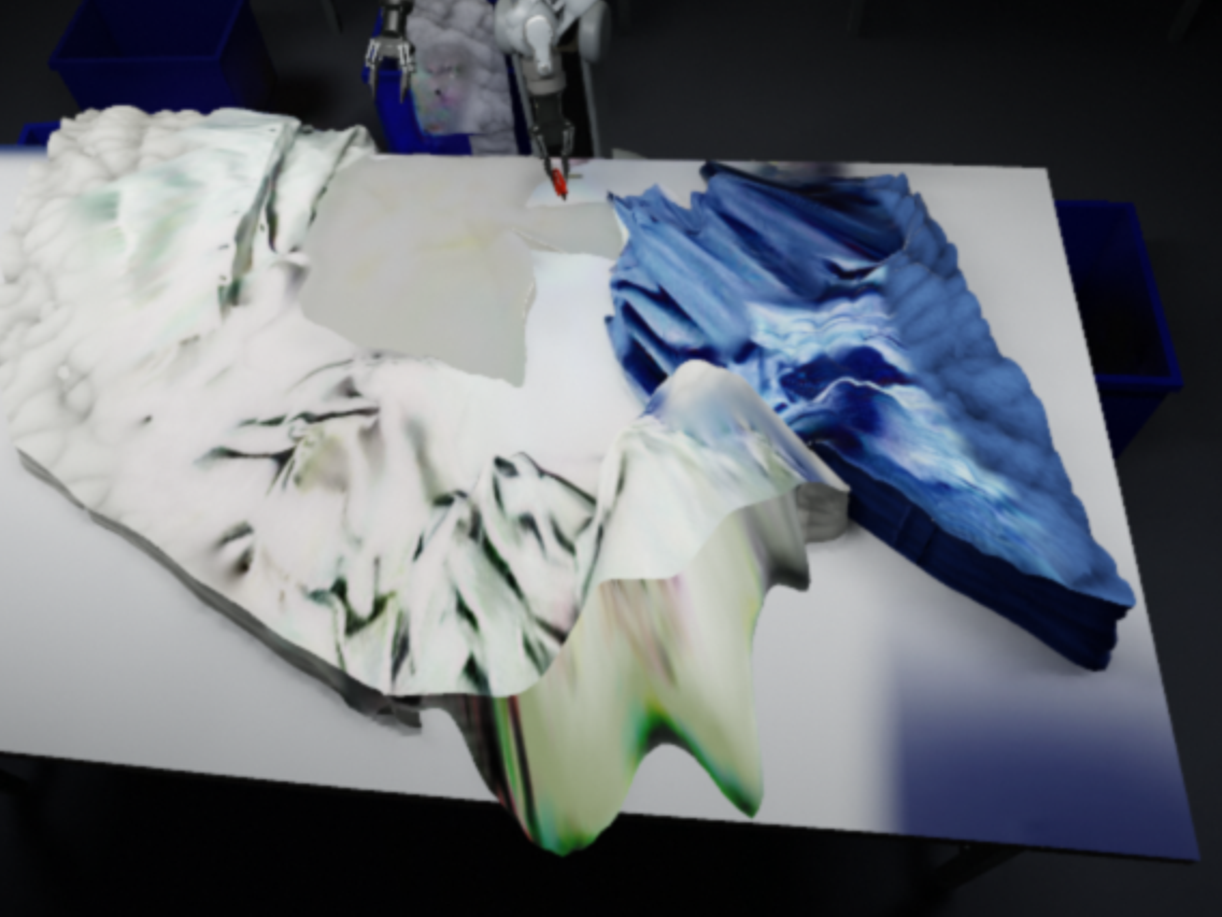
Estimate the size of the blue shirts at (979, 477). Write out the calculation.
Physical size: about 63.1 cm
Edges: (794, 354), (1116, 569)
Size in the image = sqrt((1116 - 794)^2 + (569 - 354)^2) = 387 px
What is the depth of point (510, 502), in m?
1.59
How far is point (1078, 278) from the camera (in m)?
2.85
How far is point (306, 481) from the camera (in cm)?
166.0
